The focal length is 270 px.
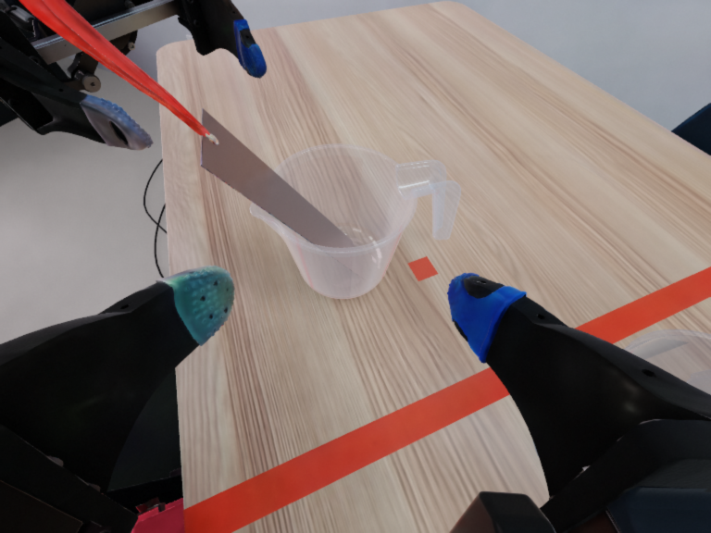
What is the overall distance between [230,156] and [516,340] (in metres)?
0.141

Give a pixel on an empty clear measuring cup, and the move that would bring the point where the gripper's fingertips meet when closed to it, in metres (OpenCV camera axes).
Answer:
(352, 191), offset (0.003, -0.063, 0.095)

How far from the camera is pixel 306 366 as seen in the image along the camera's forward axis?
0.199 meters

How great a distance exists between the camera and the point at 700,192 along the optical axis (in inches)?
11.50

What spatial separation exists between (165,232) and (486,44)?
125.4cm

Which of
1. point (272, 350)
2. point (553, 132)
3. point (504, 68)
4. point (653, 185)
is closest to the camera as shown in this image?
point (272, 350)

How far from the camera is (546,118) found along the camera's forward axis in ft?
1.183

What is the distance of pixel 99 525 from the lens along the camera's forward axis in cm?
6.4

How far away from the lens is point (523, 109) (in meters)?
0.371

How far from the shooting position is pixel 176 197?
28.4 centimetres

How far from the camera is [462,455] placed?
0.172 m

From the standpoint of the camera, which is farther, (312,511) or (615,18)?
(615,18)

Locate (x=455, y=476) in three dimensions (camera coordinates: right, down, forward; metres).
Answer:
(0.061, 0.128, 0.167)

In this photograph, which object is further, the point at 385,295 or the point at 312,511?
the point at 385,295

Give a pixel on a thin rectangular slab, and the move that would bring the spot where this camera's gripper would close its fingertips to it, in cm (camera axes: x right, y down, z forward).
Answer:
[297, 215], offset (-3.0, -3.4, 4.3)

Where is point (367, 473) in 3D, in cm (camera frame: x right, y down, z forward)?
(0.7, 12.6, 16.7)

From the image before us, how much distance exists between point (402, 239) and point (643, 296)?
0.206m

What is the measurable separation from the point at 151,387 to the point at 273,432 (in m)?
0.112

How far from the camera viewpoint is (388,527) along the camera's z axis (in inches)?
6.09
